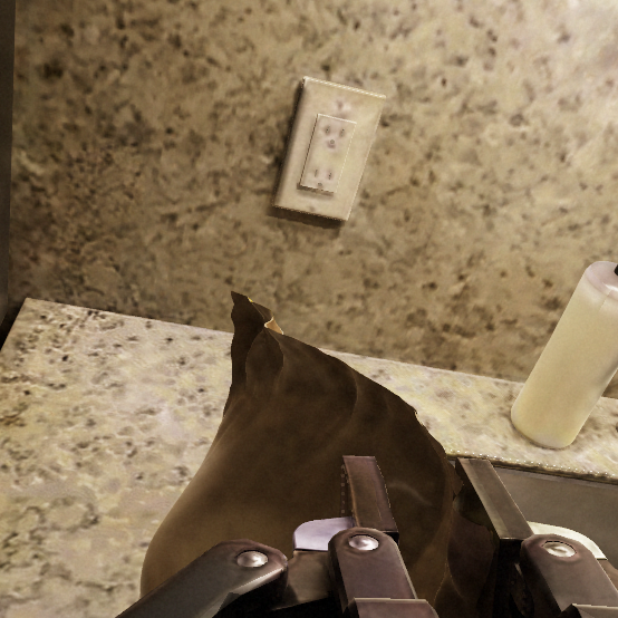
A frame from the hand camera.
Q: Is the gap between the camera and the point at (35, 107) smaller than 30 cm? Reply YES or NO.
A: NO
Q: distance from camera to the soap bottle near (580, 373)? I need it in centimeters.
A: ~64.3 cm
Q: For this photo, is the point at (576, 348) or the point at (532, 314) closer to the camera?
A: the point at (576, 348)
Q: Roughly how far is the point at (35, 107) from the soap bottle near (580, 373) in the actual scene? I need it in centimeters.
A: ~52.1 cm
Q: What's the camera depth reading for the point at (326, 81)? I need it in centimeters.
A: ~58.2 cm
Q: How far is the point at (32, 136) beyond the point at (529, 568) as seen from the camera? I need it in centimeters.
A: ~47.9 cm
